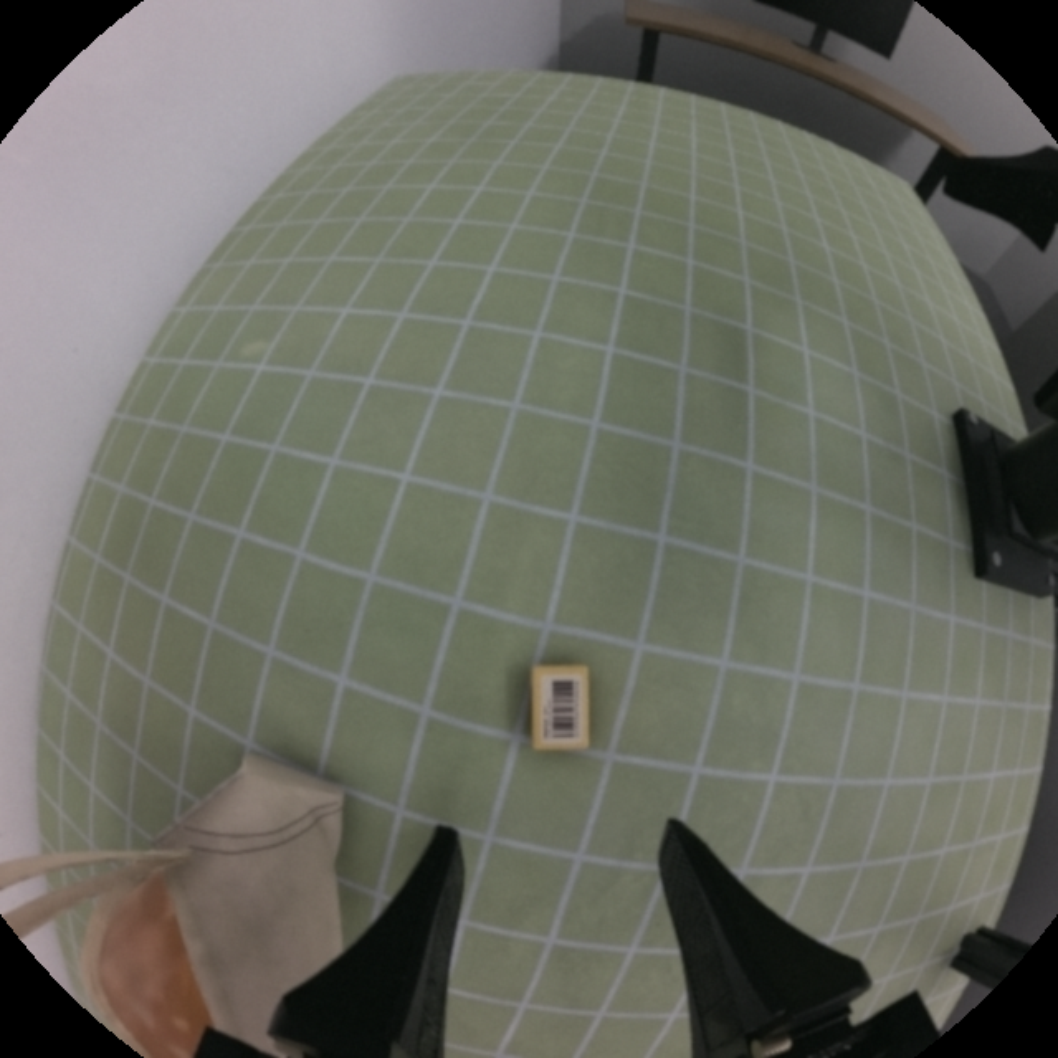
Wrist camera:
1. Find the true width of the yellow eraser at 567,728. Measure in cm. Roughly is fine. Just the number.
2
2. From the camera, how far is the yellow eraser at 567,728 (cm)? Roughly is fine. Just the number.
16
